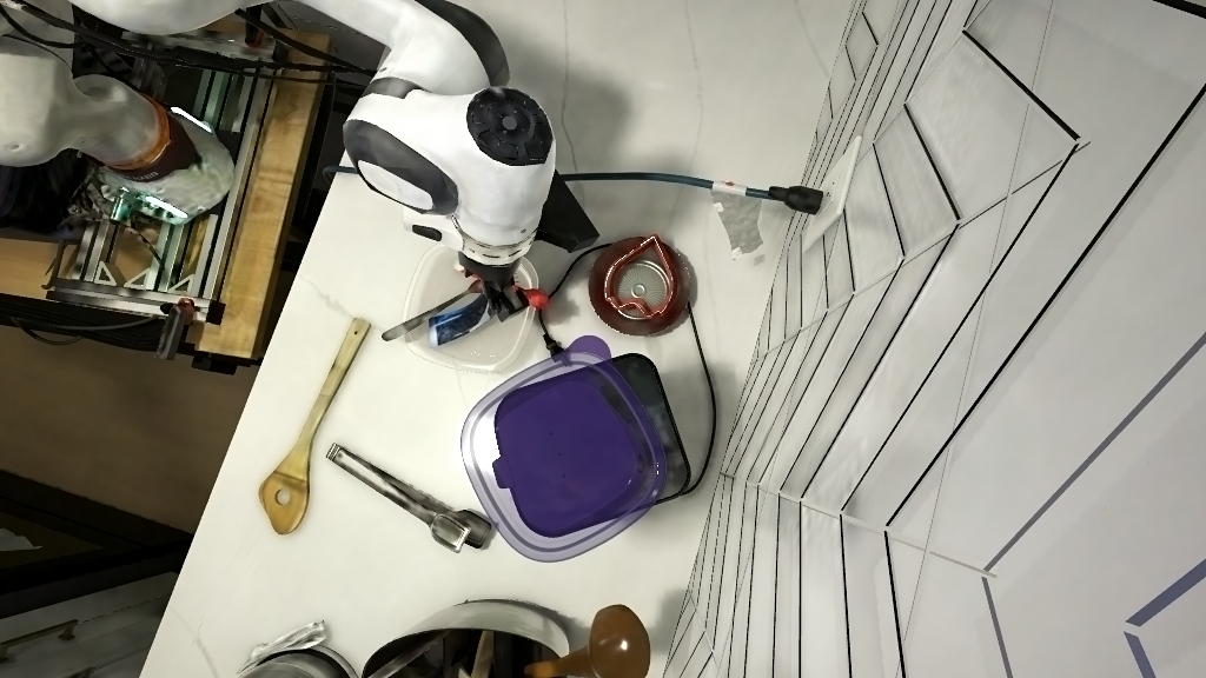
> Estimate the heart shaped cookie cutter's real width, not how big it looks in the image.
0.093m.
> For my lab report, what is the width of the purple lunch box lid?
0.171m.
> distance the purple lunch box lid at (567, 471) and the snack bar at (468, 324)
0.339m.
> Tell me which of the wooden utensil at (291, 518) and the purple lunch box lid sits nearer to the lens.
The purple lunch box lid.
